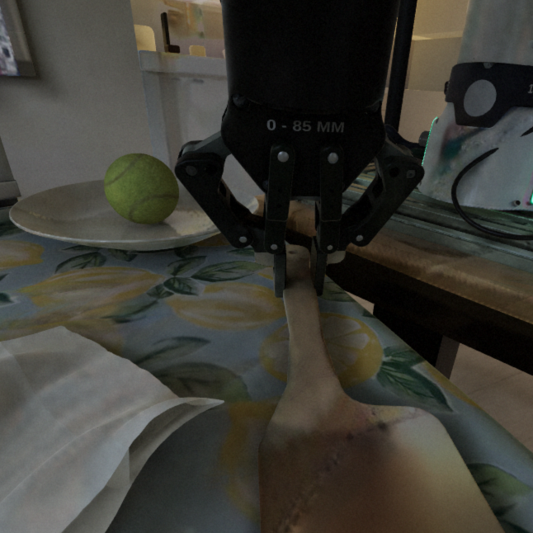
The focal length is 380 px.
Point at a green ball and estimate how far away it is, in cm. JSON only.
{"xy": [125, 182], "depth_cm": 34.1}
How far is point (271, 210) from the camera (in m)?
0.209
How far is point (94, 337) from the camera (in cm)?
23.1
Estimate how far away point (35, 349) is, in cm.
20.2
